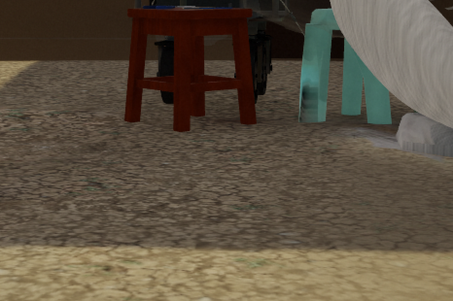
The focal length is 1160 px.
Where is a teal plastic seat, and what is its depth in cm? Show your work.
Location: (317, 76)
Endpoints: (311, 122), (318, 28)
Size in pixels = sqrt((318 - 311)**2 + (122 - 28)**2) = 94 px
Real size ~ 26.9 cm
Depth = focal length * real size / size in pixels = 1160 * 26.9 / 94 = 332.0 cm
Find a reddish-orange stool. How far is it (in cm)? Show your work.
Location: (185, 34)
Endpoints: (128, 69), (251, 69)
Size in pixels = 251 - 128 = 123 px
Real size ~ 35.7 cm
Depth = focal length * real size / size in pixels = 1160 * 35.7 / 123 = 336.7 cm
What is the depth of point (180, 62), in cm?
316.6
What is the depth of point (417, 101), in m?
2.70
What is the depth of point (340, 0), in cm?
277.2
